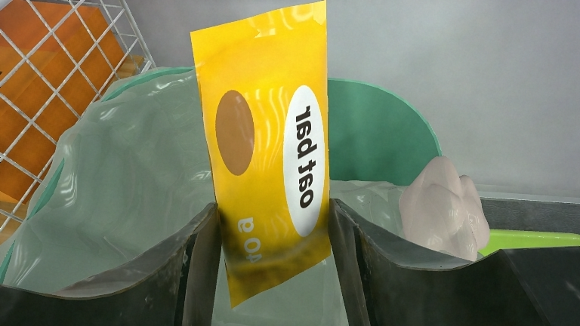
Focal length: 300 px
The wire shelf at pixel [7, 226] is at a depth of one hundred sixty-one millimetres.
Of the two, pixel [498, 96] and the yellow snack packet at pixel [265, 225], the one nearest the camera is the yellow snack packet at pixel [265, 225].
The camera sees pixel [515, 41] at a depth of two hundred sixty-seven millimetres.
